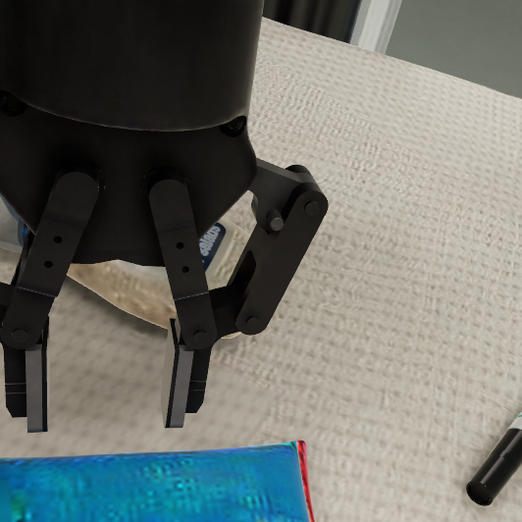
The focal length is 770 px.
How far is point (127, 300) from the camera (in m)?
0.370
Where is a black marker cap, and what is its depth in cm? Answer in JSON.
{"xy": [489, 481], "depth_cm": 36.0}
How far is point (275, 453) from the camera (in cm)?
32.6
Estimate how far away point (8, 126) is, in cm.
21.9
